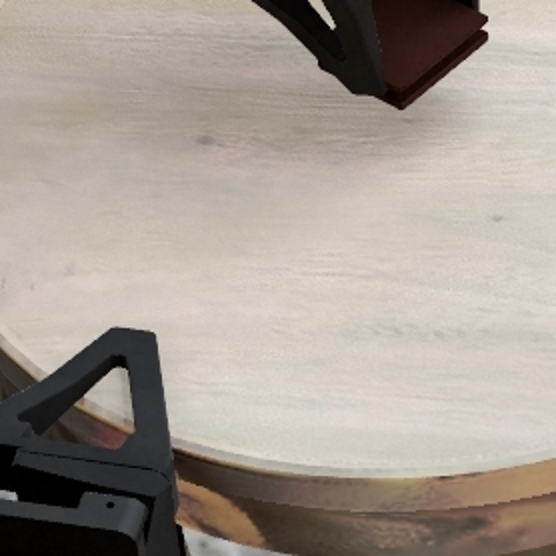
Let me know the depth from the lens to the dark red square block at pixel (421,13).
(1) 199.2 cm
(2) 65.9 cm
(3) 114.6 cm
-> 3
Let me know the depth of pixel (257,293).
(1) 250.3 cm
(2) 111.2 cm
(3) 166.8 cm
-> 2
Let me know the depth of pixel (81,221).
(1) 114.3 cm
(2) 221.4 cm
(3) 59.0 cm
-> 1
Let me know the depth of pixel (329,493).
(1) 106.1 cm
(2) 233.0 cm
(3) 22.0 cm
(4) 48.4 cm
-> 1
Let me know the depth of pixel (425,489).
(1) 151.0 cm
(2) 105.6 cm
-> 2
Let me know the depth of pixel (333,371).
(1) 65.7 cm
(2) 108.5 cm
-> 2
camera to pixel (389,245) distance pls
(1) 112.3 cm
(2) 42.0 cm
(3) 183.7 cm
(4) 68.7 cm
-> 1
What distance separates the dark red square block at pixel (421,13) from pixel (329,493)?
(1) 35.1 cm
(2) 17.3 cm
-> 2
